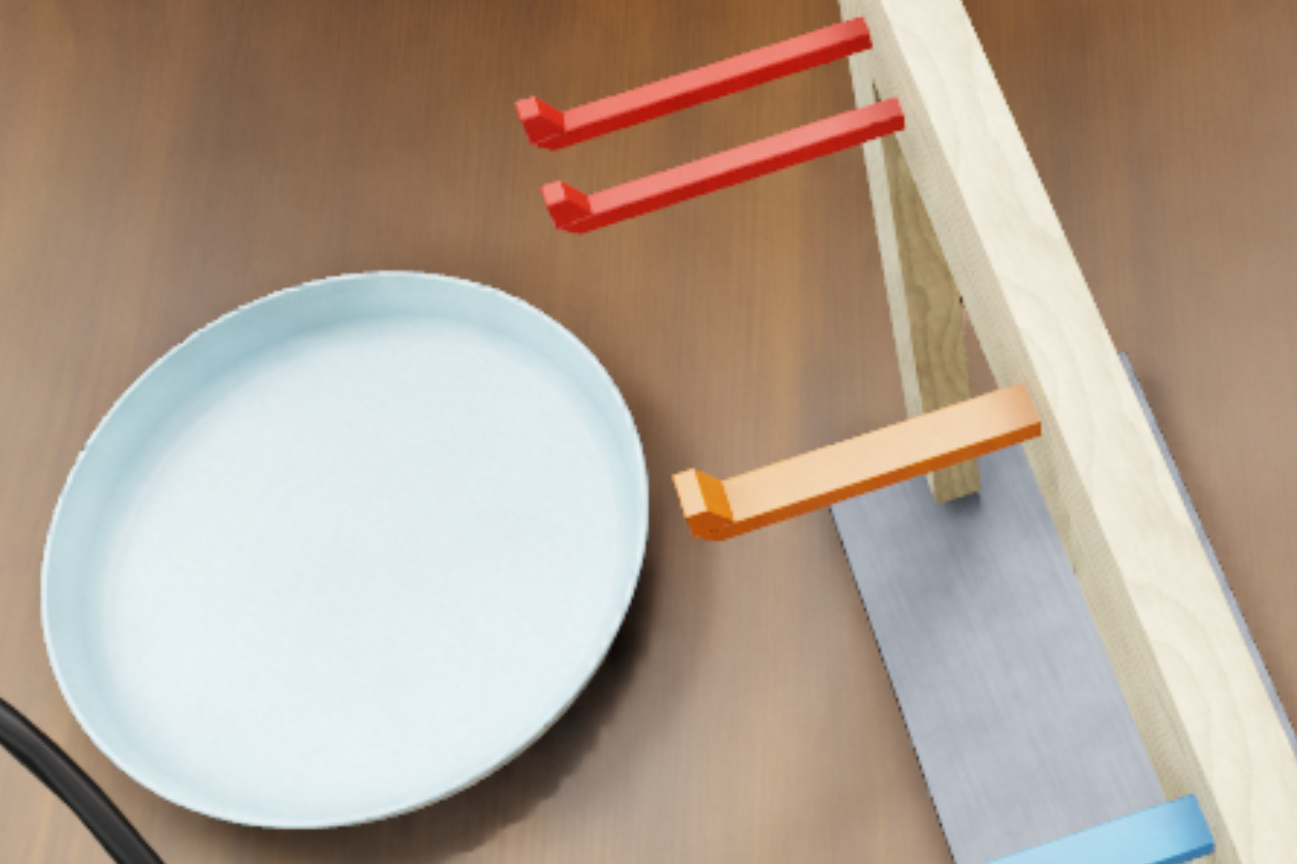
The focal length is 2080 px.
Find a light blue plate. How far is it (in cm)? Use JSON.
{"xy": [434, 577], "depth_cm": 63.2}
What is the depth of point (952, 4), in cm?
38.8
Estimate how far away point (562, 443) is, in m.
0.647
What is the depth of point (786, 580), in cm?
62.2
